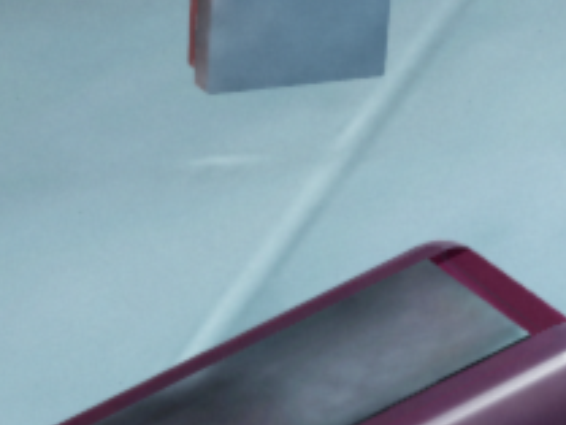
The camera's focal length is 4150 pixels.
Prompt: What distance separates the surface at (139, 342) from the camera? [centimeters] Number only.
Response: 58.5

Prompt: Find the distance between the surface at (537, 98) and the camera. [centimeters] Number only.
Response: 61.6

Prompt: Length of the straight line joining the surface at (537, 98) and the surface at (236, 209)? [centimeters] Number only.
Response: 4.8

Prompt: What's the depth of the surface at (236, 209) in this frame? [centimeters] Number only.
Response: 61.2

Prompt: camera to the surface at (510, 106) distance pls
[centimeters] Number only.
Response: 61.6

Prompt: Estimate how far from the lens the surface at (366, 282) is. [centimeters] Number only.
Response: 54.3

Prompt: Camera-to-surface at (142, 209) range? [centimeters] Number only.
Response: 62.1

